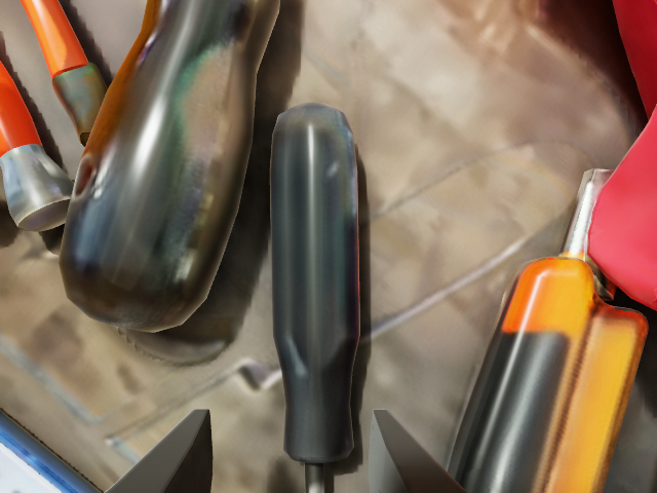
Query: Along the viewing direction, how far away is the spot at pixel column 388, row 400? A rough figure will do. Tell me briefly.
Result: Estimated at 15 cm.
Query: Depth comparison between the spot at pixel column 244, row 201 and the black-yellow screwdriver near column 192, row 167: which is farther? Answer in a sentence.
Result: The spot at pixel column 244, row 201 is farther.
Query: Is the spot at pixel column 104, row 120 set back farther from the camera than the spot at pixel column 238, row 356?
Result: No
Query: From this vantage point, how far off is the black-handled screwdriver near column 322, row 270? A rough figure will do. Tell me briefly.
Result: Maybe 13 cm.
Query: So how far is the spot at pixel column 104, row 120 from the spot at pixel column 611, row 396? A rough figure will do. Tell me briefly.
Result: Around 12 cm, point to point.
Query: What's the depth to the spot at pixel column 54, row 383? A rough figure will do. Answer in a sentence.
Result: The camera is 15 cm from the spot at pixel column 54, row 383.
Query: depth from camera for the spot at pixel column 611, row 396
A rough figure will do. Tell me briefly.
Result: Roughly 14 cm.
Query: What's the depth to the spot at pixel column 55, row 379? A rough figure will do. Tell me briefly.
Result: 15 cm.
